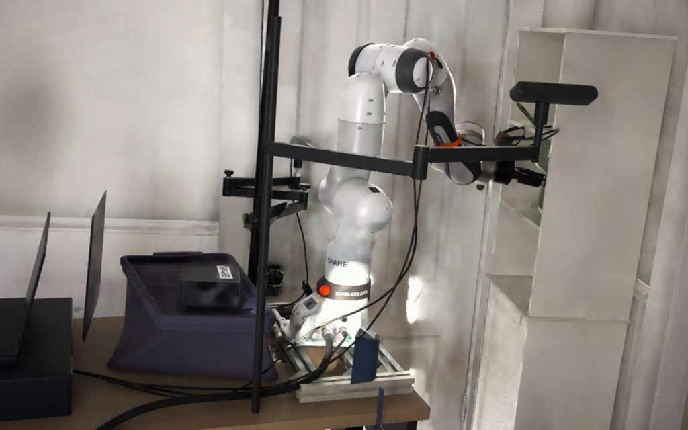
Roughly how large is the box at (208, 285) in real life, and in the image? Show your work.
Physical size ≈ 12.7 cm
Endpoints: (180, 285), (239, 285)
Size in the image = 239 - 180 = 59 px
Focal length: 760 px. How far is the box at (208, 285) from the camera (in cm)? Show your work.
Depth = focal length × physical size / size in the image = 760 × 12.7 / 59 = 163.6 cm
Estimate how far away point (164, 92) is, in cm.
237.5
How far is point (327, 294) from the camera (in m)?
1.82
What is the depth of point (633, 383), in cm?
211.8
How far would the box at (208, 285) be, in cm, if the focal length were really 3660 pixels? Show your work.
Depth = focal length × physical size / size in the image = 3660 × 12.7 / 59 = 787.8 cm
